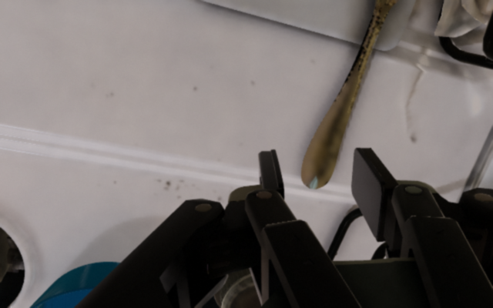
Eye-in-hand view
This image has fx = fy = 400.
what sideways move puts the gripper in line with the black metal rack located at 357,213? Give it in centimetres. Use a full sentence. The left/right gap between the gripper fingers and the black metal rack located at 357,213 measures 5.9 centimeters right.
Work out how far left or right point 358,28 is from the claw. Give it in centimetres. Use a full sentence. Laterally, point 358,28 lies away from the gripper tips by 3.9 centimeters right.
Give the lateral move that would center the gripper on the metal spoon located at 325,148. Give it in centimetres. Use a full sentence. Centering the tool tip on the metal spoon calls for a sideways translation of 2.5 centimeters right.
What left/right and up/down correction puts point 478,1 dead ahead of the jaws? Give it in centimetres. Use a full sentence. Centering the claw on point 478,1 means moving it 12.1 centimeters right and 6.2 centimeters up.
